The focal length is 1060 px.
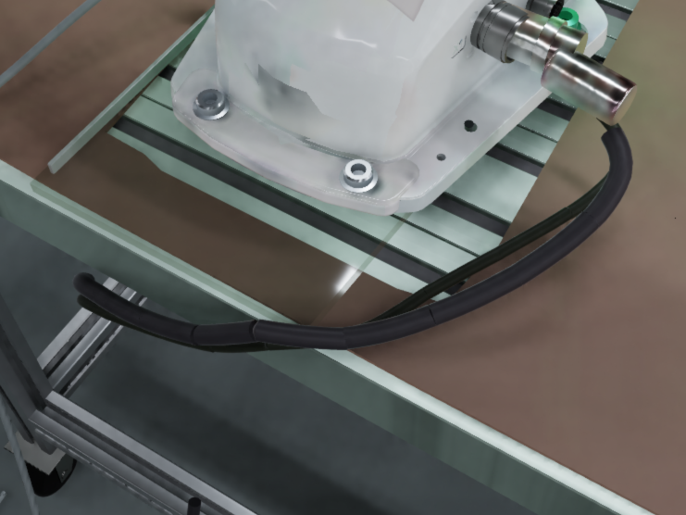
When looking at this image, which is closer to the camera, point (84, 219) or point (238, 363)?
point (84, 219)

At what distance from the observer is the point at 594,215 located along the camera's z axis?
0.431m

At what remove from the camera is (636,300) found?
465 millimetres

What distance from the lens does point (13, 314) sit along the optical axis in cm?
134.7

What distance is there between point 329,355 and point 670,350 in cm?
14.6

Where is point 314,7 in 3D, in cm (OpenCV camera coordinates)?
(-1.2, -10.2, 43.2)

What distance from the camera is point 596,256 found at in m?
0.479

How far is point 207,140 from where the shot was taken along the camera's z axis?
0.478m

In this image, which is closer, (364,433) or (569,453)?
(569,453)

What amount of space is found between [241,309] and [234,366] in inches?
32.98

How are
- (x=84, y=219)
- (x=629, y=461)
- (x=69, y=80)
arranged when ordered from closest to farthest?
(x=629, y=461) → (x=84, y=219) → (x=69, y=80)

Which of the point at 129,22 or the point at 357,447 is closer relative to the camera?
the point at 129,22

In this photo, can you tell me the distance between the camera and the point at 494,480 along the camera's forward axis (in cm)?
45.3

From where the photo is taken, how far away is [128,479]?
1.026 metres

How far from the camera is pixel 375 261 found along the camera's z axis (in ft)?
1.586

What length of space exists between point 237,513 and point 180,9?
0.570m

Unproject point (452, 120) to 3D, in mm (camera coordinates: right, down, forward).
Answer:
(49, -61, 477)

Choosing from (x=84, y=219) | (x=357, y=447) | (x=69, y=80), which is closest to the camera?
(x=84, y=219)

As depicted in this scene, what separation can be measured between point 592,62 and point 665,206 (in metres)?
0.095

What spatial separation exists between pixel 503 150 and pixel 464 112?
0.167 feet

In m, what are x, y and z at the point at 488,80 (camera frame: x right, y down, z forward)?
(0.067, -0.082, 0.489)

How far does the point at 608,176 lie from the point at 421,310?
0.095 metres

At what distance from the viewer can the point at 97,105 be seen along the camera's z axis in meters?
0.539
